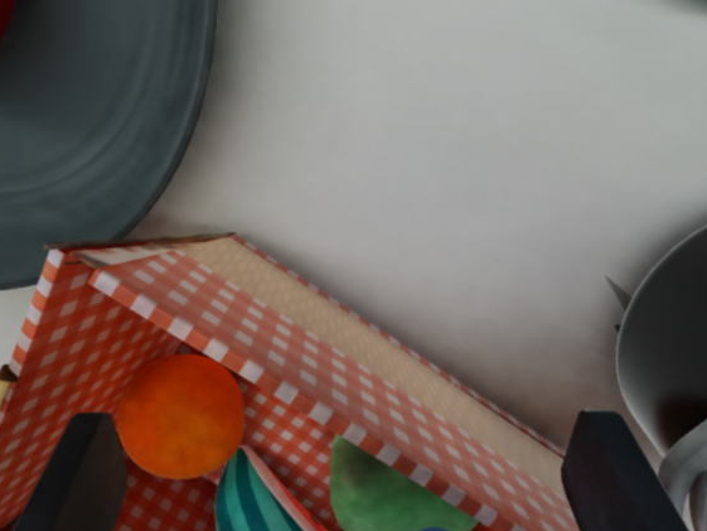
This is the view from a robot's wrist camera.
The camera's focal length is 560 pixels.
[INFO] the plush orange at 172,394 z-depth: 23 cm
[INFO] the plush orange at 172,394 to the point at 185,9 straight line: 15 cm
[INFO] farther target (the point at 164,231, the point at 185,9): the point at 164,231
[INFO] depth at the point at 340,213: 23 cm
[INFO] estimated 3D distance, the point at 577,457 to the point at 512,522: 6 cm
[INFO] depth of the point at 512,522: 16 cm
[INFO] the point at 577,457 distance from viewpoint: 11 cm
